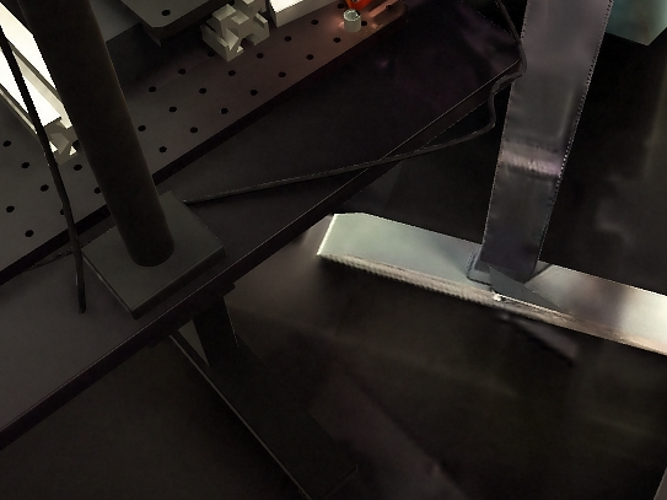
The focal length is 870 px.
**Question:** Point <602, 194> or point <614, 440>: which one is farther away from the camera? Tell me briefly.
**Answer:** That would be point <602, 194>.

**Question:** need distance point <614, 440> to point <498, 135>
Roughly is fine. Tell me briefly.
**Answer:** Around 0.6 metres, point to point.

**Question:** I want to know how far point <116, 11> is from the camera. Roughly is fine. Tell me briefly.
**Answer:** Somewhere near 0.6 metres.

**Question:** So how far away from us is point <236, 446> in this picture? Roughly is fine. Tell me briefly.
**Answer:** Point <236, 446> sits about 1.2 metres away.

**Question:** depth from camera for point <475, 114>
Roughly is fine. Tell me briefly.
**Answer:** It's roughly 1.6 metres from the lens.

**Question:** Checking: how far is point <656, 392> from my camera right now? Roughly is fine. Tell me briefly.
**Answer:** Around 1.2 metres.

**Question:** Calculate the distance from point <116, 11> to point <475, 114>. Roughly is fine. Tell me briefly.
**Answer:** Around 1.0 metres.

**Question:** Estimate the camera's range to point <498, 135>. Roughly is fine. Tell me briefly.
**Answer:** 1.5 metres.

